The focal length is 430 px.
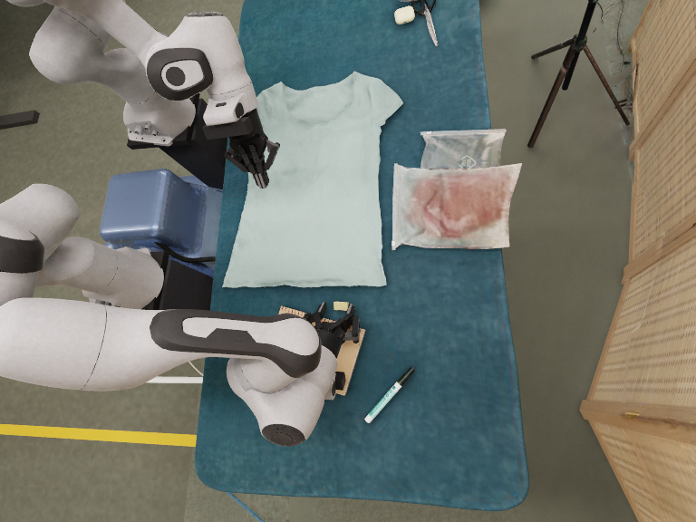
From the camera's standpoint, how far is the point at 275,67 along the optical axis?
4.038 feet

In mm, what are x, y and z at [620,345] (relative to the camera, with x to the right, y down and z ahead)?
(831, 259, 1305)

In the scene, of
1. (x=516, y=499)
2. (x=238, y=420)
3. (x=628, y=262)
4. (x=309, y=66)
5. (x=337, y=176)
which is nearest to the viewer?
(x=516, y=499)

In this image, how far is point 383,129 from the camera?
108.3 centimetres

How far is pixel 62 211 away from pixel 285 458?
661 millimetres

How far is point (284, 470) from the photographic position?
91.1 centimetres

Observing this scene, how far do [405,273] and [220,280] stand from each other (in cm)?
46.7

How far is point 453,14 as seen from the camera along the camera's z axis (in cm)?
112.5

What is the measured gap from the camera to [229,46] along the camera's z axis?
774 mm

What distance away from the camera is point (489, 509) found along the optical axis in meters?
0.80

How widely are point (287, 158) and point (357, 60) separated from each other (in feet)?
1.09

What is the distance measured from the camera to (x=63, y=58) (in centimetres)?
90.3

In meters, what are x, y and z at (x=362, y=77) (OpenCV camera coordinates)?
(0.037, -0.482, 1.124)

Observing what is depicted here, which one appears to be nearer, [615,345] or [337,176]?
[337,176]

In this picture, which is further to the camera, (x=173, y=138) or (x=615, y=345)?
(x=615, y=345)

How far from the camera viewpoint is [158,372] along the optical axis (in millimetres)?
563

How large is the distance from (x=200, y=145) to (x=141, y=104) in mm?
194
